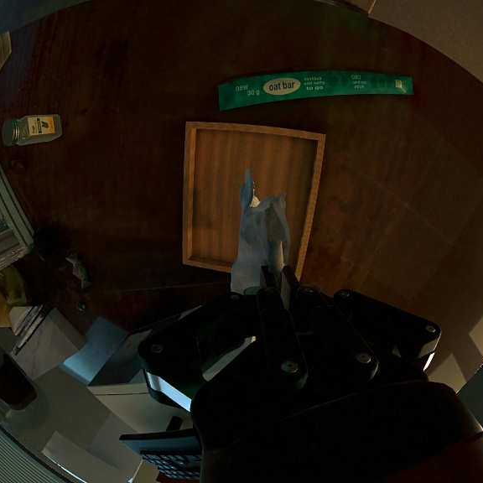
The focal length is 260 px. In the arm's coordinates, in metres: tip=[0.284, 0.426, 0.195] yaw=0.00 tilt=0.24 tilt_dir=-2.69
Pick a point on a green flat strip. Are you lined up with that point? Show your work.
Green flat strip: pixel (288, 85)
Where the gripper would land: (282, 210)
Offset right in the picture ≈ 0.003 m
Offset up in the picture ≈ 0.160 m
Picture right, in the arm's axes = (cos(yaw), sin(yaw)) = (cos(0.00), sin(0.00)) = (1.000, 0.000)
Picture up, in the arm's axes = (-sin(yaw), cos(yaw)) = (0.000, 1.000)
Move = offset right * picture right + offset up * picture up = 0.003 * (1.000, 0.000) + 0.160 * (0.000, 1.000) = (0.003, 0.160) m
Goal = tip + move = (0.284, 0.426) + (0.003, 0.160) = (0.287, 0.586) m
Distance to move = sqrt(0.003^2 + 0.160^2) = 0.160 m
Lined up (within 0.02 m)? 0.160 >= 0.02, so no
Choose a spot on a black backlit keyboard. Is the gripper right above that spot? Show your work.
Black backlit keyboard: pixel (168, 452)
Where the gripper would land: (282, 210)
Offset right in the picture ≈ -0.104 m
Offset up in the picture ≈ -0.270 m
Picture right, in the arm's axes = (cos(yaw), sin(yaw)) = (cos(0.00), sin(0.00)) = (1.000, 0.000)
Picture up, in the arm's axes = (-sin(yaw), cos(yaw)) = (0.000, 1.000)
Move = offset right * picture right + offset up * picture up = -0.104 * (1.000, 0.000) + (-0.270) * (0.000, 1.000) = (-0.104, -0.270) m
Goal = tip + move = (0.284, 0.426) + (-0.104, -0.270) = (0.180, 0.156) m
Distance to move = sqrt((-0.104)^2 + (-0.270)^2) = 0.289 m
Lined up (within 0.02 m)? 0.289 >= 0.02, so no
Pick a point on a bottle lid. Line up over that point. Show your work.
Bottle lid: pixel (11, 135)
Where the gripper would land: (282, 210)
Offset right in the picture ≈ -0.387 m
Offset up in the picture ≈ 0.138 m
Picture right, in the arm's axes = (cos(yaw), sin(yaw)) = (cos(0.00), sin(0.00)) = (1.000, 0.000)
Picture up, in the arm's axes = (-sin(yaw), cos(yaw)) = (0.000, 1.000)
Move = offset right * picture right + offset up * picture up = -0.387 * (1.000, 0.000) + 0.138 * (0.000, 1.000) = (-0.387, 0.138) m
Goal = tip + move = (0.284, 0.426) + (-0.387, 0.138) = (-0.103, 0.564) m
Distance to move = sqrt((-0.387)^2 + 0.138^2) = 0.411 m
Lined up before the move (within 0.02 m)? 0.411 >= 0.02, so no
